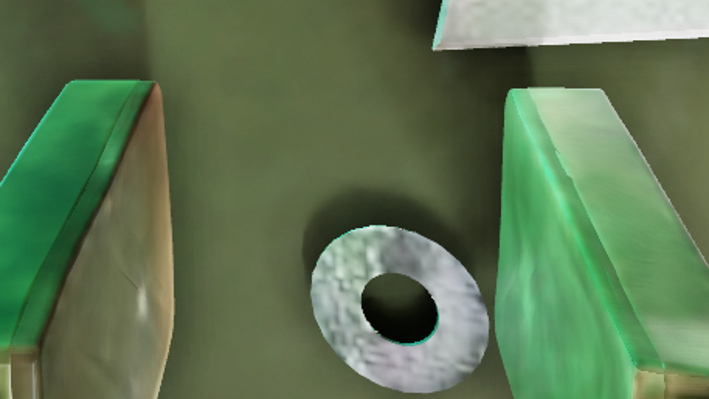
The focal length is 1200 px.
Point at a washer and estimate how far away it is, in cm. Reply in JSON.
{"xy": [461, 346], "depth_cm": 9.8}
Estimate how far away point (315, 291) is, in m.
0.098
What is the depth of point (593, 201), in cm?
7.1
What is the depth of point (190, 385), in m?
0.101
